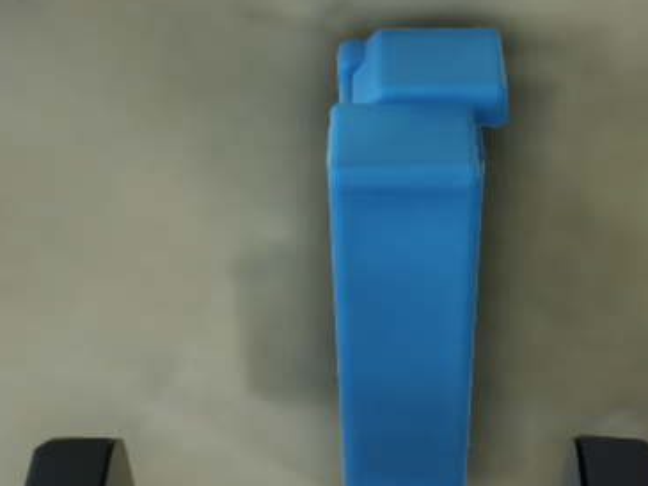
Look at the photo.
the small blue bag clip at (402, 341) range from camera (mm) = 102
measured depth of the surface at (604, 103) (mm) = 97
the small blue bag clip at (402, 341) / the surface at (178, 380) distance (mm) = 29
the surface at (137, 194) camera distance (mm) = 105
